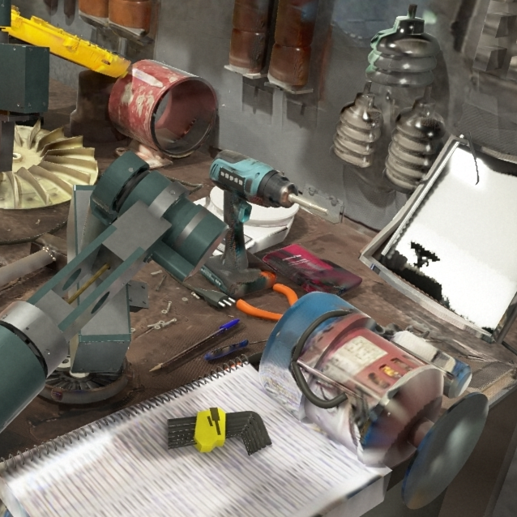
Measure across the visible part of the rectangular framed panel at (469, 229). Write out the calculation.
Actual size ≈ 22.5 cm
Edges: (424, 307), (513, 155)
Size in pixels = √((513 - 424)² + (307 - 155)²) = 176 px
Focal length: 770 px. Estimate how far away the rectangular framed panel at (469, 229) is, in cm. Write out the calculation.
Depth = focal length · actual size / size in pixels = 770 · 22.5 / 176 = 98.4 cm
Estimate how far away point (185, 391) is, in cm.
77.3
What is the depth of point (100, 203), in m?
0.553
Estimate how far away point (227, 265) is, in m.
1.015
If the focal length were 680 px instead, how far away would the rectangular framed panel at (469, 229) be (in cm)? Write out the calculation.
Depth = focal length · actual size / size in pixels = 680 · 22.5 / 176 = 86.9 cm
